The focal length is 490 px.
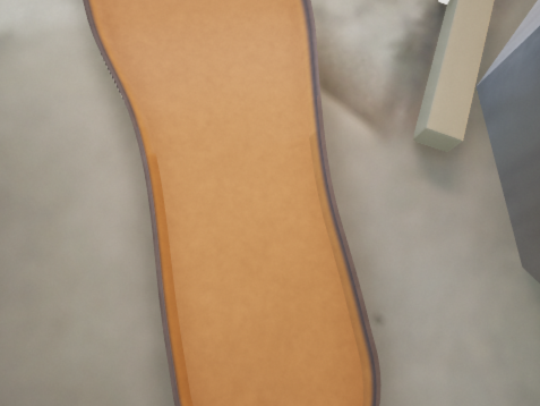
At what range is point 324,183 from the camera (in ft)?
0.506

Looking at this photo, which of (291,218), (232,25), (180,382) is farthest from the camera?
(232,25)

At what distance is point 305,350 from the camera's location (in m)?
0.140

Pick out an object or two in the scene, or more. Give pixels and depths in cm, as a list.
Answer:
- small rectangular bar (464, 1): 17.9 cm

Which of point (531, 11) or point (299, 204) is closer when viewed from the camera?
point (299, 204)

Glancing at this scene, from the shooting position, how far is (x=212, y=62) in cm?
16.9

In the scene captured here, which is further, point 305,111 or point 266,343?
point 305,111

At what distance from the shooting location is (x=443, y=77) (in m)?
0.169

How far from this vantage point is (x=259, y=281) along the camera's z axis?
0.478ft

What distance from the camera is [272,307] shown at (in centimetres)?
14.4

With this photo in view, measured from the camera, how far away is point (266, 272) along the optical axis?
14.7cm

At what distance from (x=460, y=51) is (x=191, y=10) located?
0.097 m

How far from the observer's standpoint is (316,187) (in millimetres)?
156

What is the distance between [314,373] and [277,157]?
67 mm

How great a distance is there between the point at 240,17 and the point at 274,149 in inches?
2.08

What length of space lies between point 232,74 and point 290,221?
5.6cm

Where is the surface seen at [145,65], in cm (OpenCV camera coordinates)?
(-4.2, -4.7, 16.6)

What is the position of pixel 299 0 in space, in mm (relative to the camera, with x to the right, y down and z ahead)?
(11, -73, 177)
